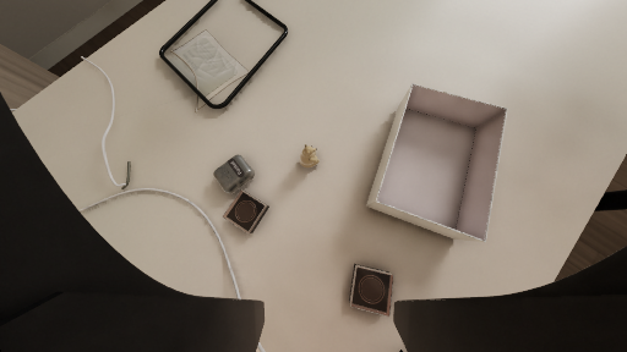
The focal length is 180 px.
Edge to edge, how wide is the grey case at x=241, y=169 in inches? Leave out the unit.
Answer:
1.8
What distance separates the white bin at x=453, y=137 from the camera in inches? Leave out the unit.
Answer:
10.3
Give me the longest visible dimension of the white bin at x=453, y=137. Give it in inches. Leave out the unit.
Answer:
6.8
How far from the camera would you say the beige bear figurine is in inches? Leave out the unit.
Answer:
9.0
